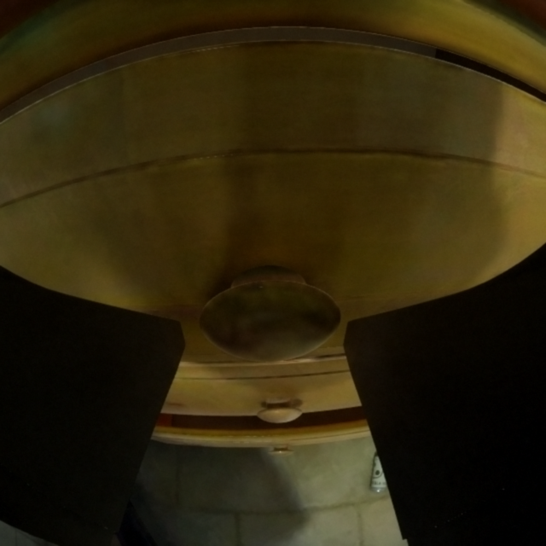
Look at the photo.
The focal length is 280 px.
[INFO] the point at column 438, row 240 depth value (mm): 82
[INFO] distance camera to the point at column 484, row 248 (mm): 86
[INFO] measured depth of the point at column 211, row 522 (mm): 480
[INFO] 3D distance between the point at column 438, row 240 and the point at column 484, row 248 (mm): 27
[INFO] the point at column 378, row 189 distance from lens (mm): 67
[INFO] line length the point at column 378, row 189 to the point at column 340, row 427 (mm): 389
